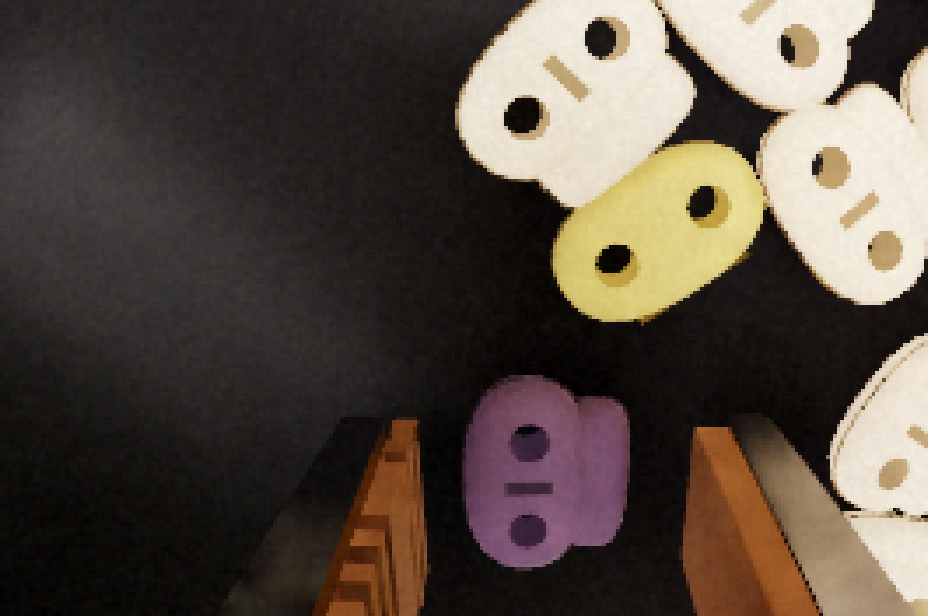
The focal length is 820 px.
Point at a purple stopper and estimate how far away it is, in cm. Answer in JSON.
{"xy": [565, 495], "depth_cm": 7.8}
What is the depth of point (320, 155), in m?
0.071
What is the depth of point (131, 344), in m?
0.079
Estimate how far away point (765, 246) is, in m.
0.073
